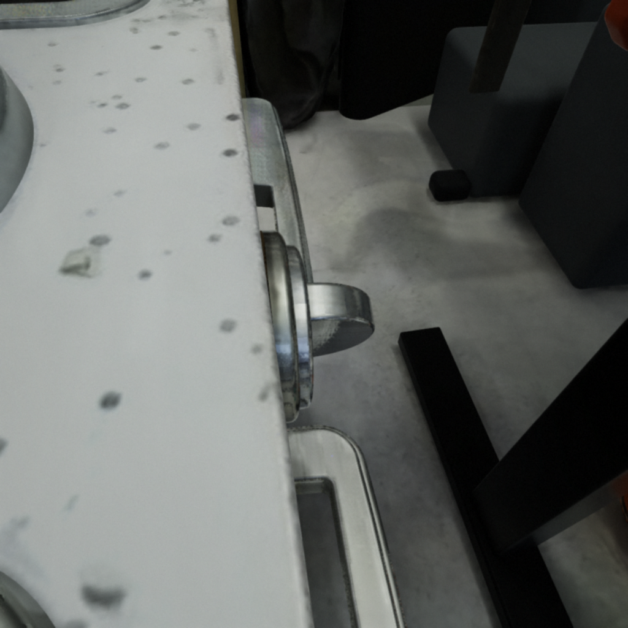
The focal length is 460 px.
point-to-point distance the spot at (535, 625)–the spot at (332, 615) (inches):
8.6
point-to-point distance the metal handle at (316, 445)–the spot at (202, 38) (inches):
6.0
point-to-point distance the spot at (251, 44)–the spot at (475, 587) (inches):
42.8
